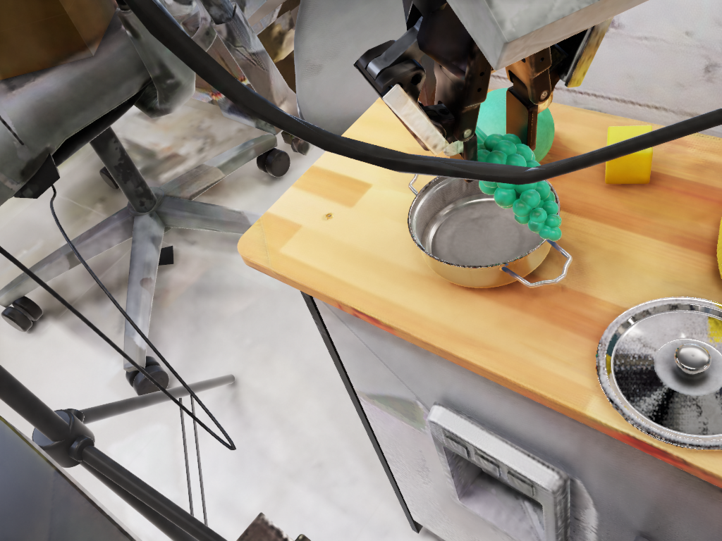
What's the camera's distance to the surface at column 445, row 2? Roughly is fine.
Approx. 28cm
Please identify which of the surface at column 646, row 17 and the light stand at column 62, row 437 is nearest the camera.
The surface at column 646, row 17
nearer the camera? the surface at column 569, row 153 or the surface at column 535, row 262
The surface at column 535, row 262
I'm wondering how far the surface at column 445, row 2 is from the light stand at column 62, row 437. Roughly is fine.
Approx. 56cm
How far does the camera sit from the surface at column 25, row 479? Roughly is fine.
Approx. 26cm
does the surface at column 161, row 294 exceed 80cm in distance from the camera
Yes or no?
Yes
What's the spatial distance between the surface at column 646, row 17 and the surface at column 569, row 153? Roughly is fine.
Approx. 11cm
